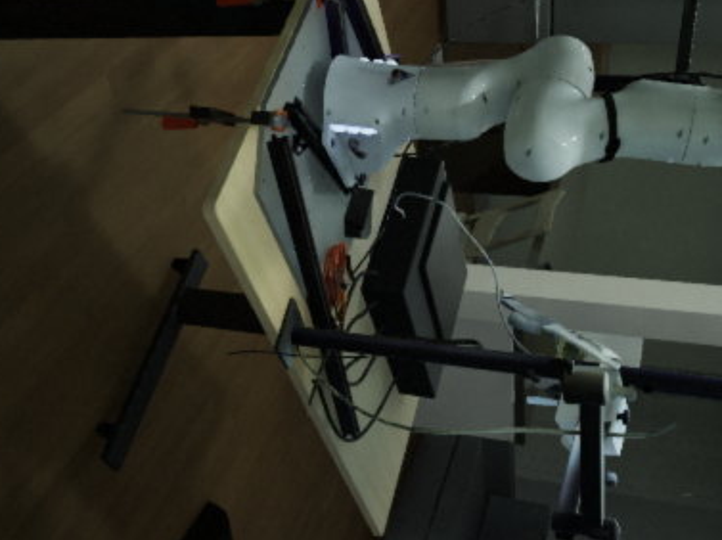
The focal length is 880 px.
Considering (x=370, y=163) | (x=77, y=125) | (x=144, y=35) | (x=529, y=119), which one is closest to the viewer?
(x=529, y=119)

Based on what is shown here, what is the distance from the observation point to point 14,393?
1.98 m

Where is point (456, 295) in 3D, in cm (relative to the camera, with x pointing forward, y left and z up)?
(207.9, -22.6, -6.1)

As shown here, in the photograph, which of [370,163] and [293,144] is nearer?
[293,144]

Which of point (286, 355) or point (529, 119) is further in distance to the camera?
point (286, 355)

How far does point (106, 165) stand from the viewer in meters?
2.23

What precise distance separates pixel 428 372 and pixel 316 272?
63.2 centimetres

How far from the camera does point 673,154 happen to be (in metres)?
1.25

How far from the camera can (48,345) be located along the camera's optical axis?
207.7 centimetres

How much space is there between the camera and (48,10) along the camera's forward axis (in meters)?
1.60

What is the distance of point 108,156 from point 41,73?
0.31 metres

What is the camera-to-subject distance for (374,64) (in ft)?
4.52

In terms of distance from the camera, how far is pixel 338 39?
4.710 ft

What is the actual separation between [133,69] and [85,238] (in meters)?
0.47

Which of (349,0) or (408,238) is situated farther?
(408,238)

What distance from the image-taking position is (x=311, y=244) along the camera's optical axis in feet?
4.57

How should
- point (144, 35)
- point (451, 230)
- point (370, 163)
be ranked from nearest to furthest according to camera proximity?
point (370, 163) < point (144, 35) < point (451, 230)

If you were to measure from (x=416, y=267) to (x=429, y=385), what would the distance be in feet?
1.16

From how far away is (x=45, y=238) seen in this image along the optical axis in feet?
6.67

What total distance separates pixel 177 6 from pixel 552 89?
67.1 centimetres

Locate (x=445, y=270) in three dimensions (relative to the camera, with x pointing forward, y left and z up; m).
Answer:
(1.945, -0.186, -0.002)

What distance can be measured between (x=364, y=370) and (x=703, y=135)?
33.60 inches

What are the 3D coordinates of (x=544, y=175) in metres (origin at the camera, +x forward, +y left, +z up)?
(1.248, -0.259, 0.133)
